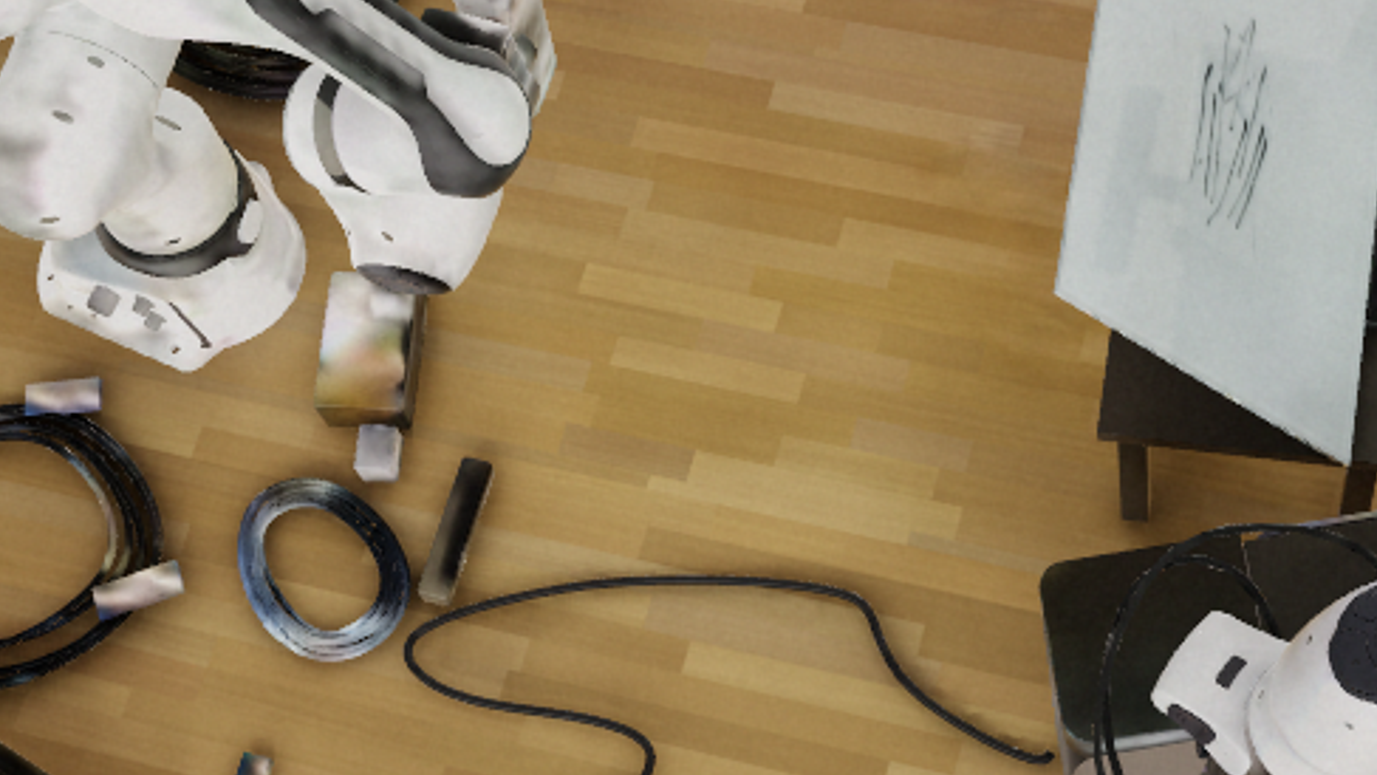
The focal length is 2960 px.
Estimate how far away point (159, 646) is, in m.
2.291
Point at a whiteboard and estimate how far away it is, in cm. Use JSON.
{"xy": [1220, 145], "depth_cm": 194.6}
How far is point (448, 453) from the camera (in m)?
2.316
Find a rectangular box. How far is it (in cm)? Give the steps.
Pixel: (374, 332)
Opposite edges: (322, 346), (420, 360)
Apparent span = √((420 - 322)² + (360 - 346)²) = 99 px
True span ≈ 7.7 cm
Distance from the camera = focal length · true span / apparent span = 2960 · 7.7 / 99 = 230.2 cm
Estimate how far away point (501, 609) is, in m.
2.258
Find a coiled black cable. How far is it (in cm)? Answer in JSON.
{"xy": [38, 403], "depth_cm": 236.8}
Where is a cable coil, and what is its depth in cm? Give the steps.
Pixel: (340, 496)
Opposite edges: (257, 615), (384, 520)
Apparent span = √((384 - 257)² + (615 - 520)²) = 159 px
True span ≈ 12.1 cm
Distance from the camera = focal length · true span / apparent span = 2960 · 12.1 / 159 = 225.3 cm
